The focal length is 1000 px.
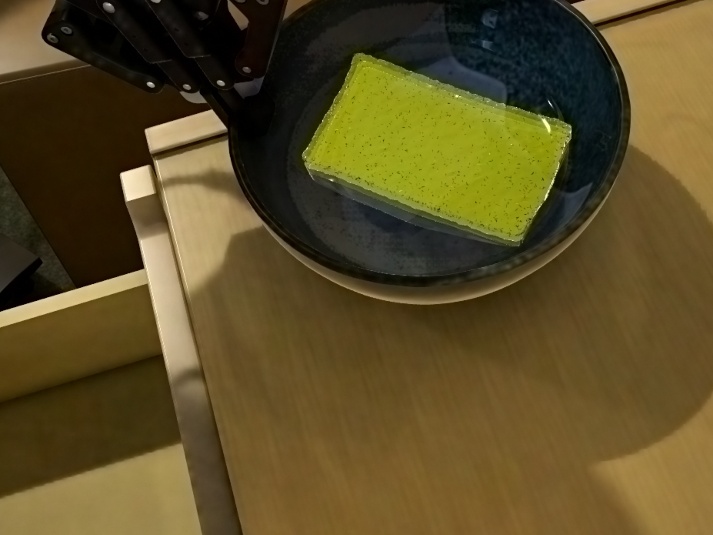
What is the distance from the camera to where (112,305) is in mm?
627

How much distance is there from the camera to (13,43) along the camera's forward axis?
2.124 feet

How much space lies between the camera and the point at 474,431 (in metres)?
0.464

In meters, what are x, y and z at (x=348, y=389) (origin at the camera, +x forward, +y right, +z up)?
(0.478, -0.004, -0.059)

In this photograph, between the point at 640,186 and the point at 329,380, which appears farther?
the point at 640,186

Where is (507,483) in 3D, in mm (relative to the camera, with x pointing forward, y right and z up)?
(451, 68, -97)

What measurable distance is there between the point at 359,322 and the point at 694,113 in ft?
0.700

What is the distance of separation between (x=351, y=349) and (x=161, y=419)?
0.237m

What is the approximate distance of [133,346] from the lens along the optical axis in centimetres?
68.0

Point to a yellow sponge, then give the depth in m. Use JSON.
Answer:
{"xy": [370, 159], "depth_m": 0.491}

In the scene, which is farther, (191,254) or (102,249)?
(102,249)

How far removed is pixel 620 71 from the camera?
0.457 meters

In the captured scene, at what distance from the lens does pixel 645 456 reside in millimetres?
452

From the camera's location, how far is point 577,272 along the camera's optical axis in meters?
0.499

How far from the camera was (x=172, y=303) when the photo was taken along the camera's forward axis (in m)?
0.552

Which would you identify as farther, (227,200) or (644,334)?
(227,200)

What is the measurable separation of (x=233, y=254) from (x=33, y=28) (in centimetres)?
24.9

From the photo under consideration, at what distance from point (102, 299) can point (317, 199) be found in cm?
18.8
